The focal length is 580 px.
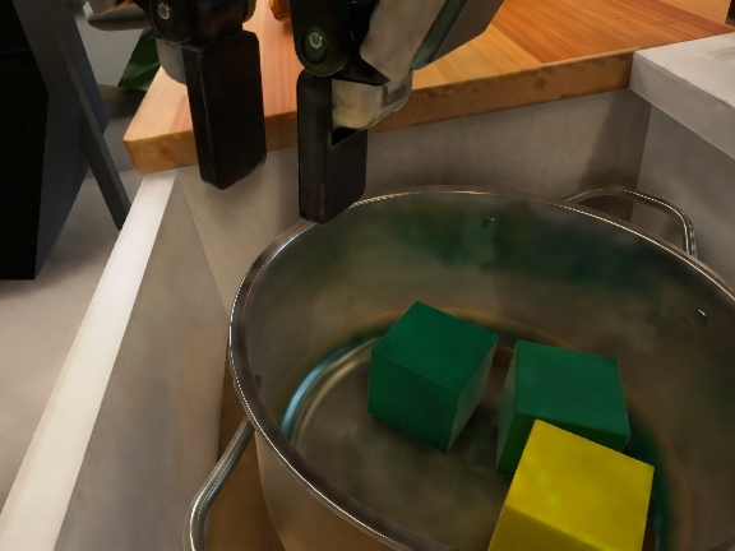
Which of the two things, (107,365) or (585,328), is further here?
(585,328)

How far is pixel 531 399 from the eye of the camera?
0.163 meters

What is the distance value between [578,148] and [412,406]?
0.350 ft

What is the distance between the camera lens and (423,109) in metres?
0.188

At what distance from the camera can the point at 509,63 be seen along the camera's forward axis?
0.192 meters

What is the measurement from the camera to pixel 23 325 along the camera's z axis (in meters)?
1.073

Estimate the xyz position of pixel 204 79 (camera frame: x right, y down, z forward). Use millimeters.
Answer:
(-40, -48, 138)

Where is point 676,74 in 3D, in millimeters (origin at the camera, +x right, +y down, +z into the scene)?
(86, -56, 167)

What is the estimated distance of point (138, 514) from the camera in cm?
11.8

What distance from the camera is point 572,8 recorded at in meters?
0.233

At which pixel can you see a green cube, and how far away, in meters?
(440, 347), 0.178 meters

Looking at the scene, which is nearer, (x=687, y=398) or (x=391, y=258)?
(x=687, y=398)

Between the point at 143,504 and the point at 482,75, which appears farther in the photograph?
the point at 482,75

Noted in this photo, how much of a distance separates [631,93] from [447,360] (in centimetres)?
10.8

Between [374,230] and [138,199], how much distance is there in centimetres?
7.6

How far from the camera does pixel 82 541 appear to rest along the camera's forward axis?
94 millimetres

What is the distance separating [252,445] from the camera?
18.7cm

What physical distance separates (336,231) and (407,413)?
0.061 metres
